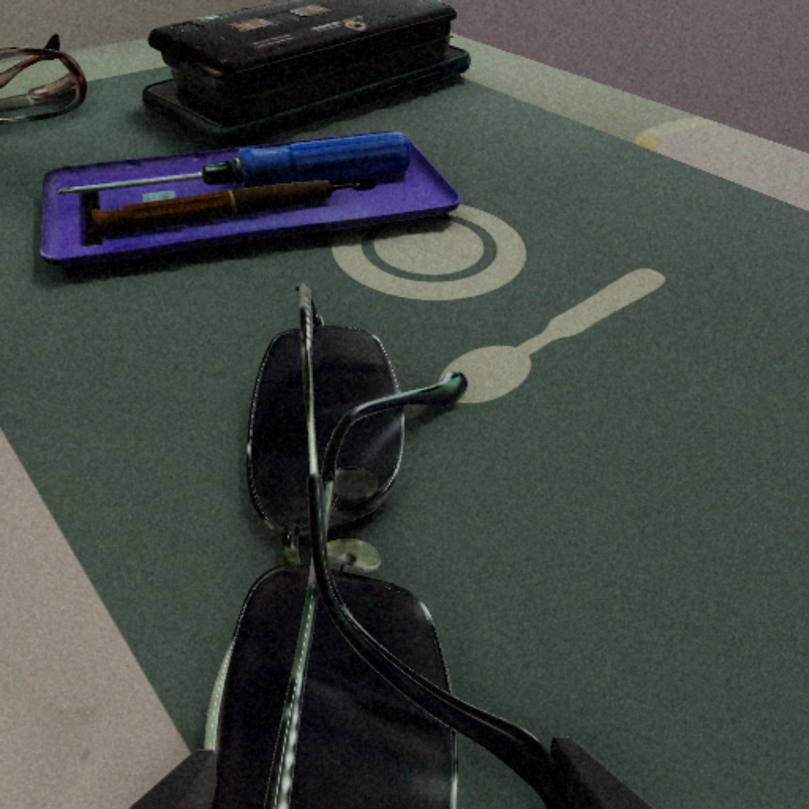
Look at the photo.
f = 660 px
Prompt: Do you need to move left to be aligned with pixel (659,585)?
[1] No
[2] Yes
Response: 1

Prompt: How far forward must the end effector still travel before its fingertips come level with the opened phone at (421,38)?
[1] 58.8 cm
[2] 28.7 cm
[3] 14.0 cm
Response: 2

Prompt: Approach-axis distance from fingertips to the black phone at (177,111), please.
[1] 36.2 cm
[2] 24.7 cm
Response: 2

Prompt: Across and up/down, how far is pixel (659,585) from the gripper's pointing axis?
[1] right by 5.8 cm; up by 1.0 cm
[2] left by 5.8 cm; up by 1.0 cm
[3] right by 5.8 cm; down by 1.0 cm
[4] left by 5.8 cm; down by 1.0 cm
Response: 1

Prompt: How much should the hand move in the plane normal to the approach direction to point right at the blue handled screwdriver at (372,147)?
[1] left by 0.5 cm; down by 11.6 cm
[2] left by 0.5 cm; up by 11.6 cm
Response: 2

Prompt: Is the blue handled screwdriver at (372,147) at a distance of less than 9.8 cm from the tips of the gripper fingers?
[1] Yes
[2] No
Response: 2

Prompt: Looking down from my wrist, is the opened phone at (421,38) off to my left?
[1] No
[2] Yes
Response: 1

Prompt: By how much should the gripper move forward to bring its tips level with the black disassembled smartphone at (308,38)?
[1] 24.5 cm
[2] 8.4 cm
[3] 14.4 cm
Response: 1

